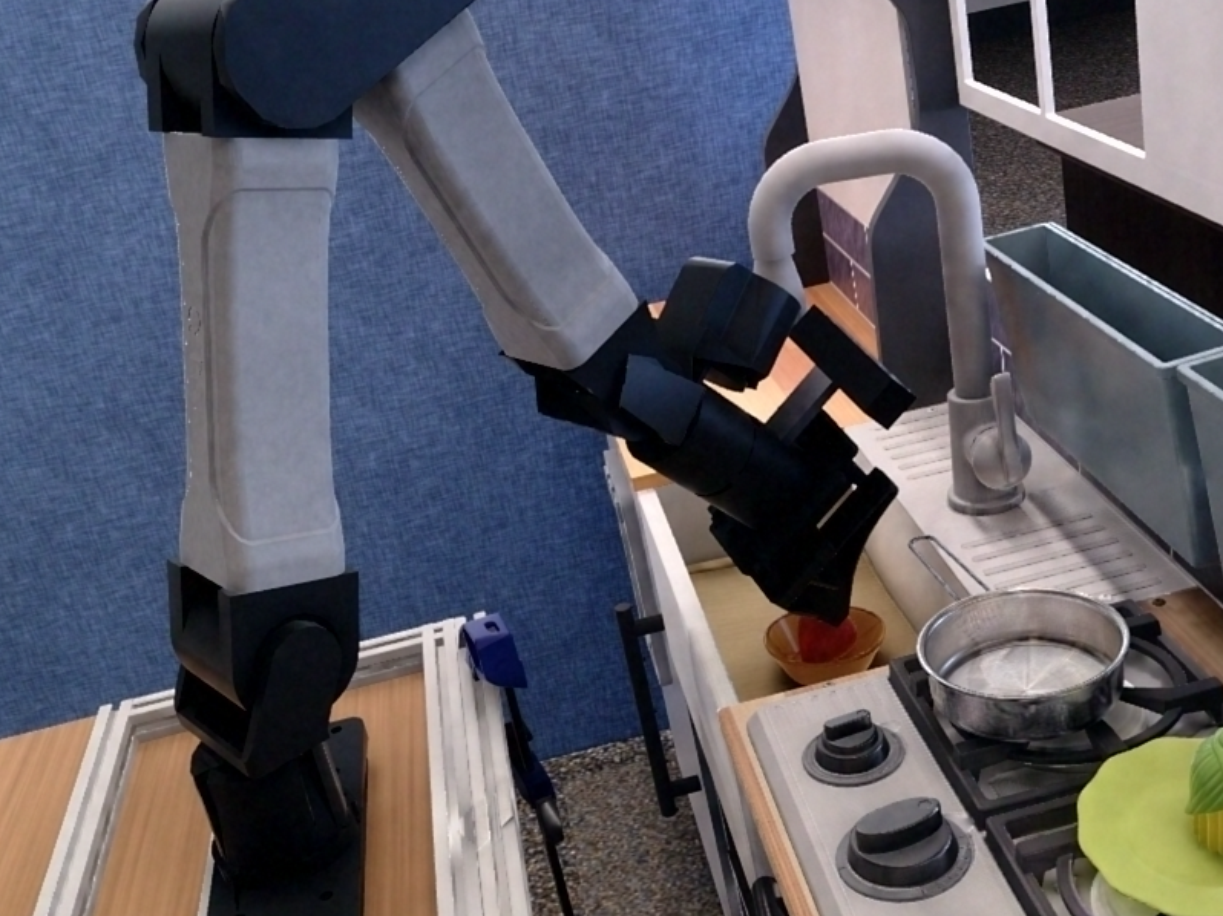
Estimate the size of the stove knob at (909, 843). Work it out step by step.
Real span ≈ 4.6 cm
Opposite edges: (850, 867), (950, 827)
Apparent span = √((950 - 850)² + (867 - 827)²) = 108 px
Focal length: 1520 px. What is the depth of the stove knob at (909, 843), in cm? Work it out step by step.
Depth = focal length × real span / apparent span = 1520 × 4.6 / 108 = 64.7 cm
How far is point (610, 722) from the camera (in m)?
1.673
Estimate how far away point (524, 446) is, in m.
1.536
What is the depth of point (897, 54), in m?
1.047
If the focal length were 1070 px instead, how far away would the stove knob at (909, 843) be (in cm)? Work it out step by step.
Depth = focal length × real span / apparent span = 1070 × 4.6 / 108 = 45.6 cm
